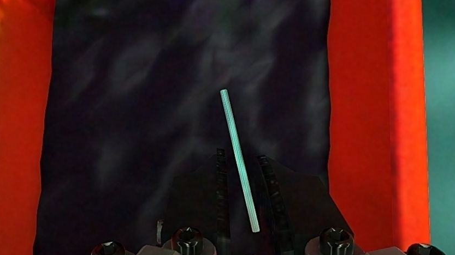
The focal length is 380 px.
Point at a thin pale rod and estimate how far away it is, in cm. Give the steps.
Position in the image: (250, 202)
Endpoints: (223, 90), (256, 232)
Apparent size = sqrt((256 - 223)^2 + (232 - 90)^2) = 146 px
Real size: about 5.2 cm
Distance from the camera = focal length * real size / apparent size = 380 * 5.2 / 146 = 13.5 cm
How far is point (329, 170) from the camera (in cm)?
14.1
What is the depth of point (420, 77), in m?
0.101
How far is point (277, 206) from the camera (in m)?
0.085
